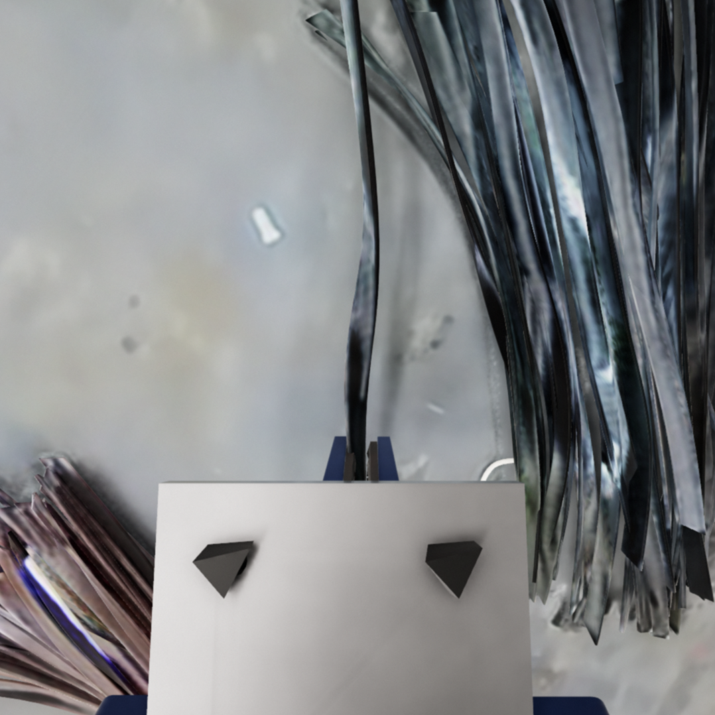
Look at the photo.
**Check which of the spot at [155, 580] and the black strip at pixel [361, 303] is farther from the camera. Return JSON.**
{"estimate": "black strip at pixel [361, 303]"}

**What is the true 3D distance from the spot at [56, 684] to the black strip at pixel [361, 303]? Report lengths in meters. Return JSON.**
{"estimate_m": 0.181}

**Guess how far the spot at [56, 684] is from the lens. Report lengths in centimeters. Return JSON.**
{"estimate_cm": 18.6}

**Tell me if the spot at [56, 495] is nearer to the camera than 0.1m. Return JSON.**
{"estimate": false}

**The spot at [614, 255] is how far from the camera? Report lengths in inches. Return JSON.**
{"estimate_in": 5.6}

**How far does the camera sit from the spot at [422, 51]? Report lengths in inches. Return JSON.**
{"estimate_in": 5.5}

